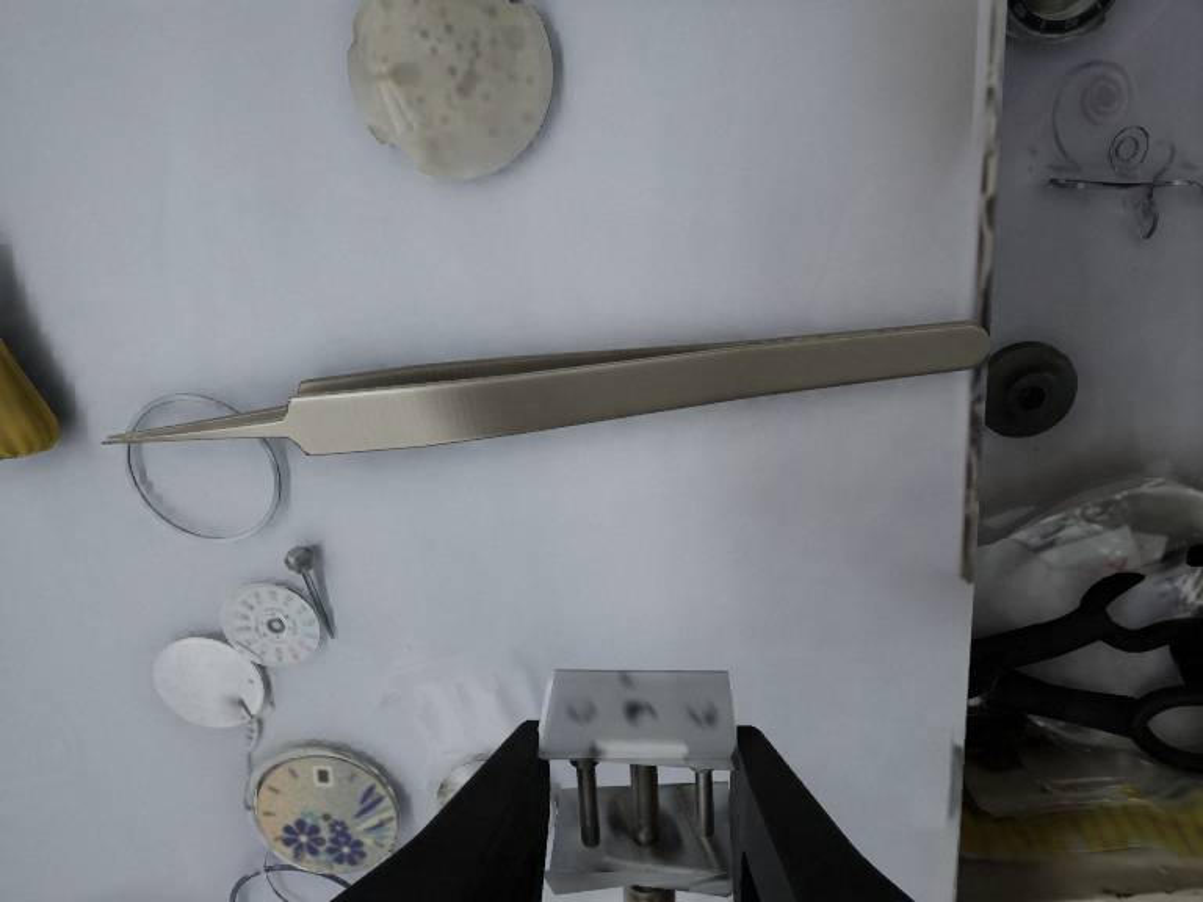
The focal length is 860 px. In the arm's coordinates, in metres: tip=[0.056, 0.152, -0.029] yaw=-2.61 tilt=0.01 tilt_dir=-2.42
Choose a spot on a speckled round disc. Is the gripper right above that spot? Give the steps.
Speckled round disc: pixel (442, 63)
Going straight down, the gripper lands at: (642, 592)
Offset right in the image ≈ -0.028 m
Offset up in the image ≈ 0.085 m
Image right, in the arm's axes = (cos(yaw), sin(yaw)) = (cos(-2.61), sin(-2.61)) = (-0.862, -0.507)
Image up, in the arm's axes = (-sin(yaw), cos(yaw)) = (0.507, -0.862)
Move = offset right × image right + offset up × image up = -0.028 × (-0.862, -0.507) + 0.085 × (0.507, -0.862) = (0.067, -0.059) m
Goal = tip + move = (0.056, 0.152) + (0.067, -0.059) = (0.123, 0.093) m
Length of the move = √(0.067² + (-0.059)²) = 0.089 m
Lined up (within 0.02 m)? 0.089 ≥ 0.02, so no
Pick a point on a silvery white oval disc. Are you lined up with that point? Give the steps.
Silvery white oval disc: pixel (224, 700)
Going straight down, the gripper lands at: (642, 592)
Offset right in the image ≈ -0.079 m
Offset up in the image ≈ -0.023 m
Image right, in the arm's axes = (cos(yaw), sin(yaw)) = (cos(-2.61), sin(-2.61)) = (-0.862, -0.507)
Image up, in the arm's axes = (-sin(yaw), cos(yaw)) = (0.507, -0.862)
Move = offset right × image right + offset up × image up = -0.079 × (-0.862, -0.507) + (-0.023) × (0.507, -0.862) = (0.056, 0.060) m
Goal = tip + move = (0.056, 0.152) + (0.056, 0.060) = (0.112, 0.212) m
Length of the move = √(0.056² + 0.060²) = 0.082 m
Lined up (within 0.02 m)? 0.082 ≥ 0.02, so no
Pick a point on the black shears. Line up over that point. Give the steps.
Black shears: pixel (1034, 700)
Going straight down, the gripper lands at: (642, 592)
Offset right in the image ≈ 0.145 m
Offset up in the image ≈ -0.132 m
Image right, in the arm's axes = (cos(yaw), sin(yaw)) = (cos(-2.61), sin(-2.61)) = (-0.862, -0.507)
Image up, in the arm's axes = (-sin(yaw), cos(yaw)) = (0.507, -0.862)
Move = offset right × image right + offset up × image up = 0.145 × (-0.862, -0.507) + (-0.132) × (0.507, -0.862) = (-0.192, 0.040) m
Goal = tip + move = (0.056, 0.152) + (-0.192, 0.040) = (-0.136, 0.192) m
Length of the move = √((-0.192)² + 0.040²) = 0.196 m
Lined up to begin with (within 0.02 m)? 0.196 ≥ 0.02, so no
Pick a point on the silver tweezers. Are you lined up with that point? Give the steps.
Silver tweezers: pixel (585, 398)
Going straight down, the gripper lands at: (642, 592)
Offset right in the image ≈ -0.009 m
Offset up in the image ≈ 0.039 m
Image right, in the arm's axes = (cos(yaw), sin(yaw)) = (cos(-2.61), sin(-2.61)) = (-0.862, -0.507)
Image up, in the arm's axes = (-sin(yaw), cos(yaw)) = (0.507, -0.862)
Move = offset right × image right + offset up × image up = -0.009 × (-0.862, -0.507) + 0.039 × (0.507, -0.862) = (0.028, -0.029) m
Goal = tip + move = (0.056, 0.152) + (0.028, -0.029) = (0.084, 0.123) m
Length of the move = √(0.028² + (-0.029)²) = 0.040 m
Lined up (within 0.02 m)? 0.040 ≥ 0.02, so no
